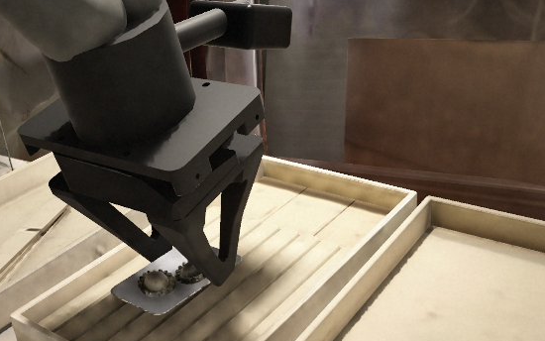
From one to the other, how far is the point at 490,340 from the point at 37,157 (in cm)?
96.7

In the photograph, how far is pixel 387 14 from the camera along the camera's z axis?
0.687m

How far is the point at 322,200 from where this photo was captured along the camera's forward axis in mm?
478

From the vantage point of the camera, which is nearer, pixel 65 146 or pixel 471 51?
pixel 65 146

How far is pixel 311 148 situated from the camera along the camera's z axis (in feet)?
2.645

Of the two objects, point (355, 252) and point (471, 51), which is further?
point (471, 51)

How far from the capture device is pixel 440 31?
2.154 ft

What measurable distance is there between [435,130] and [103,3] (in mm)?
379

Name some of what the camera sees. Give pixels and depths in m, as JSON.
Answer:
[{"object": "long beige divider", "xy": [22, 261], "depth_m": 0.441}, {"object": "white earring card", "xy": [176, 283], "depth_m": 0.356}]

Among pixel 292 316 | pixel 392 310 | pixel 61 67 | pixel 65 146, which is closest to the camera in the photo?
pixel 61 67

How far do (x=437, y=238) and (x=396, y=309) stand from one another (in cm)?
7.8

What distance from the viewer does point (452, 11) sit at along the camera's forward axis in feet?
2.109

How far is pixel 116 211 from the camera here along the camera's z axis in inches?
13.67

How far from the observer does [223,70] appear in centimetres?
65.1

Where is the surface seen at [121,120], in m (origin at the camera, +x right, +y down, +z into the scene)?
(-0.063, -0.021, 0.283)

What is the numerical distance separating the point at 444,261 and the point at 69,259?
8.97 inches

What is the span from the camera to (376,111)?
23.98 inches

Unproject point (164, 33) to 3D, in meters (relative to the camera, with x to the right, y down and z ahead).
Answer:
(-0.044, -0.056, 0.280)
